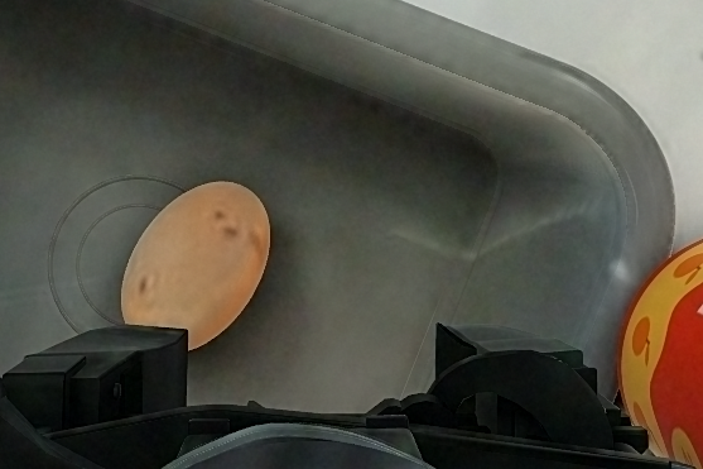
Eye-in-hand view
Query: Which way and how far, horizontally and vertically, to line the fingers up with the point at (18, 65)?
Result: 89 mm left, 72 mm up.
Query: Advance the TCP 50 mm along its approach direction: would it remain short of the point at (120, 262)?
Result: Yes.
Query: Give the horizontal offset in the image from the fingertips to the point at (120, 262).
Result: 58 mm left.
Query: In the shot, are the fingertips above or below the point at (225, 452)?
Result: Above.
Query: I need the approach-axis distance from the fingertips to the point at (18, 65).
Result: 119 mm.
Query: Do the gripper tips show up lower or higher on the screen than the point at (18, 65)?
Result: Lower.
